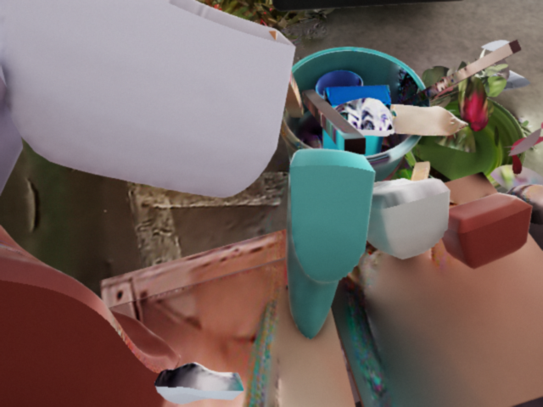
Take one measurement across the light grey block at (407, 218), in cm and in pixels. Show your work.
Real span ≈ 10.8 cm
Endpoints: (405, 258), (410, 180)
Span in the image = √((410 - 405)² + (258 - 180)²) = 78 px
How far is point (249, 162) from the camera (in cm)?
37.7
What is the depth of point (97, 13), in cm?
29.3
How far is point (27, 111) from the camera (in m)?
0.286
